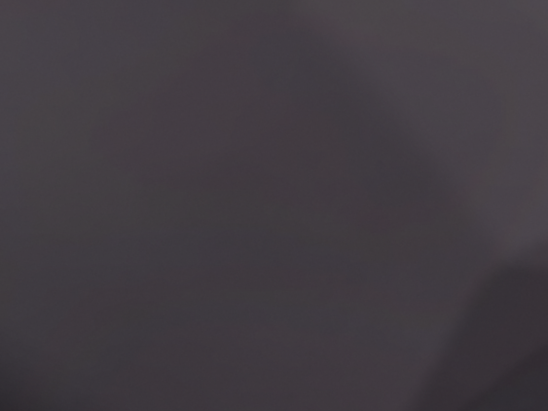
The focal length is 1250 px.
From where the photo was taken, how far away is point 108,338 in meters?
0.10

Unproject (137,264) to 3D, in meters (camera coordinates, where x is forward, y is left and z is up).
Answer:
(0.098, 0.011, -0.005)

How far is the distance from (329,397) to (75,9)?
1.45 inches

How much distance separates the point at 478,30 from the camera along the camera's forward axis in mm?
99

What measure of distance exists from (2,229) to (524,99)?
0.04 m

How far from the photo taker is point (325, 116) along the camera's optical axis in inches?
3.89

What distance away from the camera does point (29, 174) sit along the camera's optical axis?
0.327 feet

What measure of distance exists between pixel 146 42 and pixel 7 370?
2.8cm

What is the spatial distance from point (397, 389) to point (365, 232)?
0.01 meters

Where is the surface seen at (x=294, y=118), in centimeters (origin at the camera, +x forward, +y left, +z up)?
(9.9, -0.2, 0.7)

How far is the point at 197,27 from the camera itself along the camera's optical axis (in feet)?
0.33

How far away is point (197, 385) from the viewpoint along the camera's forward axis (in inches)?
3.80

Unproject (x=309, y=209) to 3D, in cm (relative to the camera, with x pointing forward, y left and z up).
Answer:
(9.8, -0.3, 0.0)

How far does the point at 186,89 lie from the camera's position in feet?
0.33

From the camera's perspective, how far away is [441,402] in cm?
9.5

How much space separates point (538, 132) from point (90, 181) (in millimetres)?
35

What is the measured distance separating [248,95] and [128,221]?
0.01 m

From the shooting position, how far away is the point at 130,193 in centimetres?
9.9
